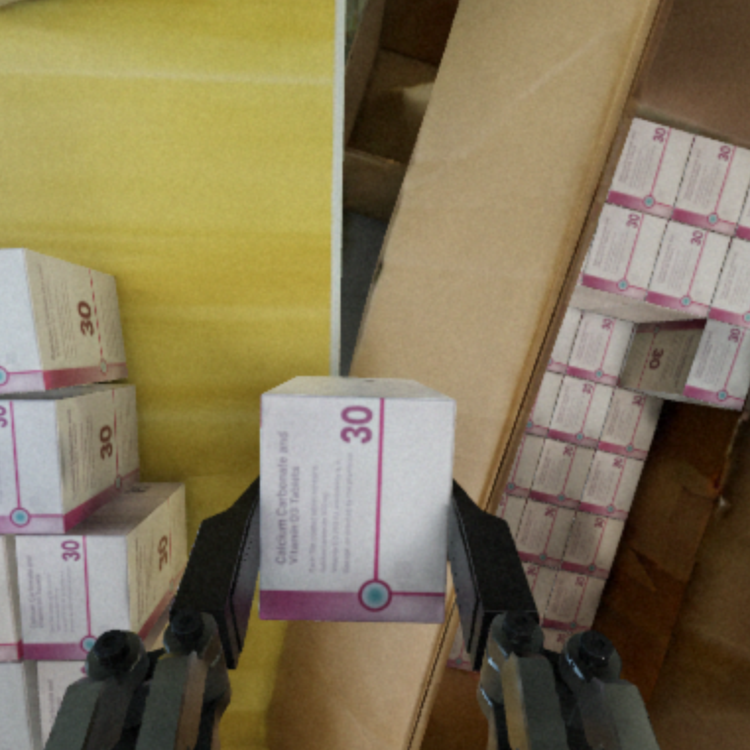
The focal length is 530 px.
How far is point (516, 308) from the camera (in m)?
0.264
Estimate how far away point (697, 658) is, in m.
0.400
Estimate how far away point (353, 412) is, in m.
0.136
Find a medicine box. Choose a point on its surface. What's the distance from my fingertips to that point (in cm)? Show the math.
Where the fingertips would meet: pixel (355, 467), depth ≈ 16.2 cm
Medicine box: pixel (380, 451), depth ≈ 13.8 cm
Forward = object depth - fingertip depth = 13.8 - 16.2 = -2.4 cm
Right of the fingertips ≈ 0.7 cm
Down from the fingertips ≈ -0.6 cm
Total distance = sqrt(forward^2 + right^2 + down^2) = sqrt((-2.4)^2 + 0.7^2 + (-0.6)^2) = 2.6 cm
